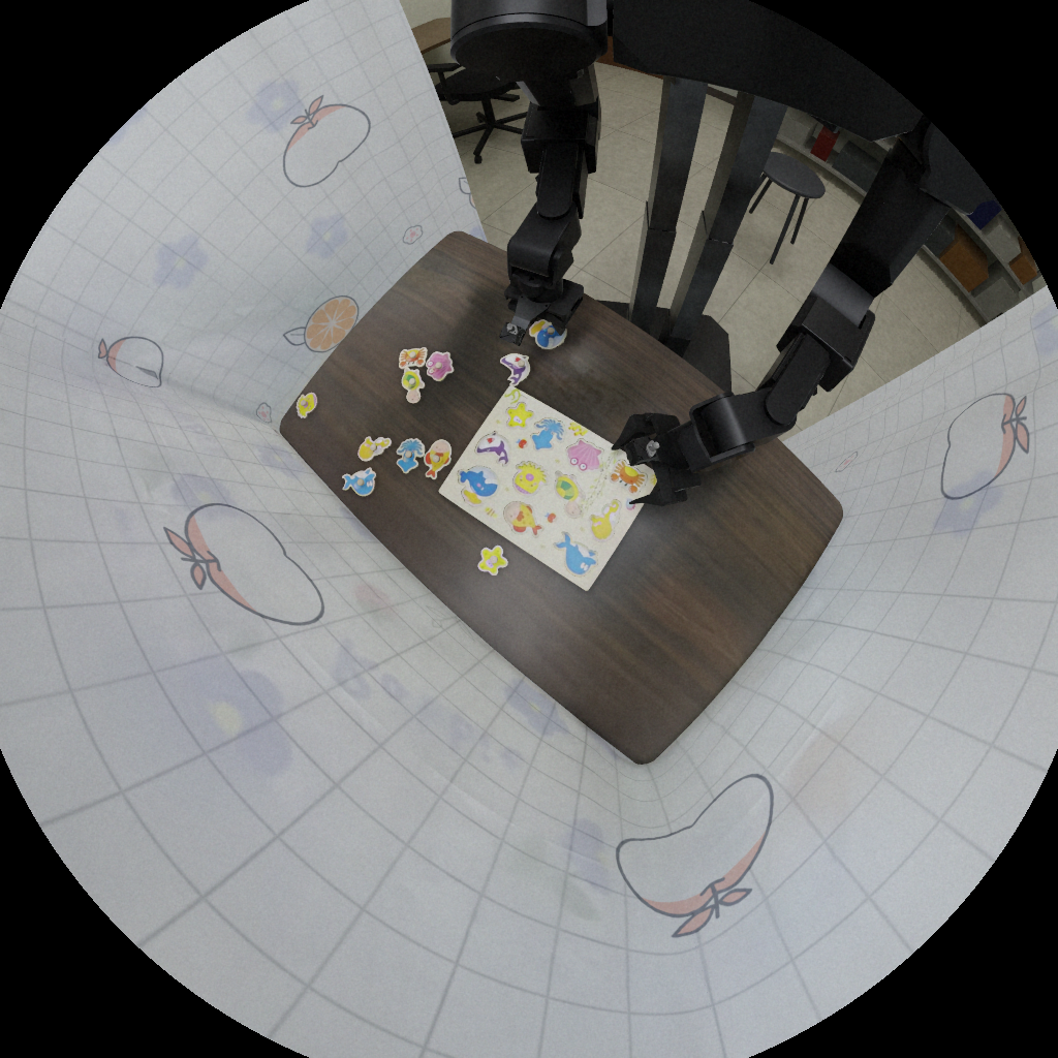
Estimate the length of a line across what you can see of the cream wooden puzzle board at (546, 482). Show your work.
Actual size: about 29.6 cm
Edge pixels: (475, 436), (624, 533)
Apparent size = sqrt((624 - 475)^2 + (533 - 436)^2) = 178 px
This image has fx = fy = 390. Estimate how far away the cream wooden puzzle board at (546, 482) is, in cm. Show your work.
Distance = focal length * actual size / apparent size = 390 * 29.6 / 178 = 64.9 cm
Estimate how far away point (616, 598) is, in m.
0.614
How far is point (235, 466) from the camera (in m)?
0.490
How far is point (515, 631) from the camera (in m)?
0.631
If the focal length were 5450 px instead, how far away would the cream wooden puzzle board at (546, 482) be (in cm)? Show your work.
Distance = focal length * actual size / apparent size = 5450 * 29.6 / 178 = 906.3 cm
